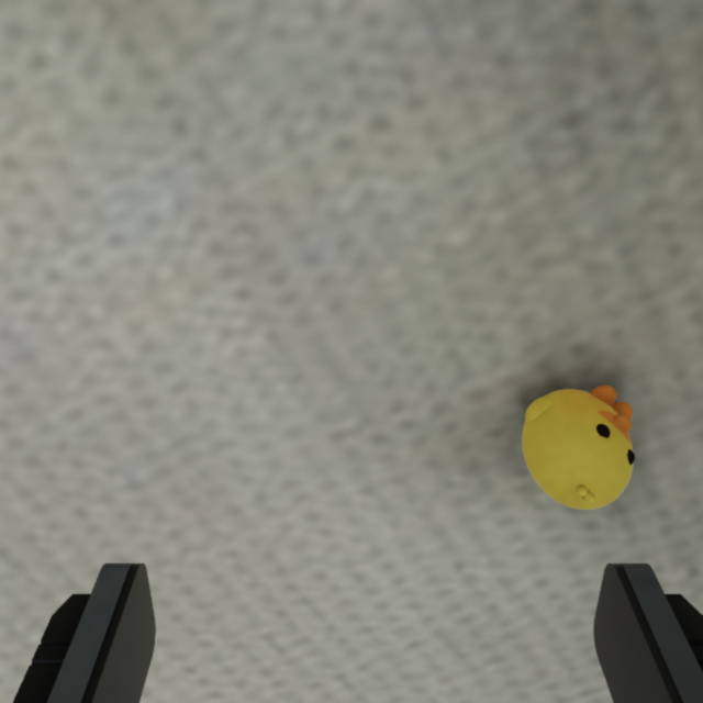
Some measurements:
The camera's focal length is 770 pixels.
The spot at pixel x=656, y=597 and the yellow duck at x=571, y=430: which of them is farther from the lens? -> The yellow duck at x=571, y=430.
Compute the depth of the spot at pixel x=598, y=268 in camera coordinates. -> 22.1 cm.
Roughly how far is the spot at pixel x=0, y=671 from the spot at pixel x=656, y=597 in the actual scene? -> 26.6 cm.
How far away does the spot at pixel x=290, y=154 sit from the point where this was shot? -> 20.7 cm.
